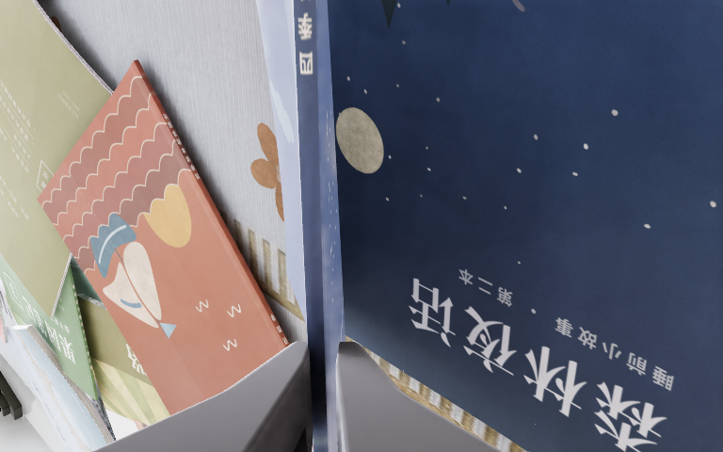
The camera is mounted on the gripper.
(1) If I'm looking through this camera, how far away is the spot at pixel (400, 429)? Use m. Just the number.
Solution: 0.073
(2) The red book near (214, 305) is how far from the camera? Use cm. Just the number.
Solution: 38.4
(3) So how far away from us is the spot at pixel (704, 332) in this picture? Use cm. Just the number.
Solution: 18.5
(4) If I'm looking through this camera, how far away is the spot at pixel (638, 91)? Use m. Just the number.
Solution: 0.174
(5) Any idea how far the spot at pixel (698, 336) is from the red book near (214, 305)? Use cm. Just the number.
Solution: 25.0
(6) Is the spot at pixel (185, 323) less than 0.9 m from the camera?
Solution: yes
